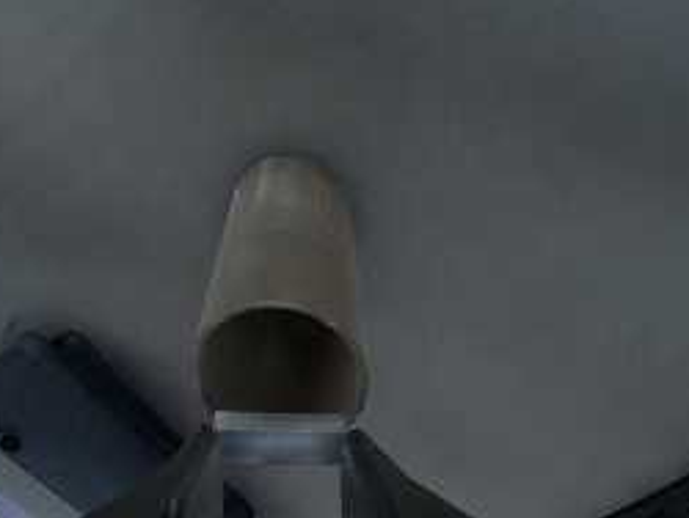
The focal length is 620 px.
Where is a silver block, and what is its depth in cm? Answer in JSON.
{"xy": [310, 439], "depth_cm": 13.9}
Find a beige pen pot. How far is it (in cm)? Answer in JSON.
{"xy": [310, 326], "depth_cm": 22.2}
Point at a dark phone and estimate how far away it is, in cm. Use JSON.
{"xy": [108, 373], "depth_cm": 29.1}
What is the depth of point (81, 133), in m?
0.23
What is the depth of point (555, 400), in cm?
30.0
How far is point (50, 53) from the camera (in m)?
0.21
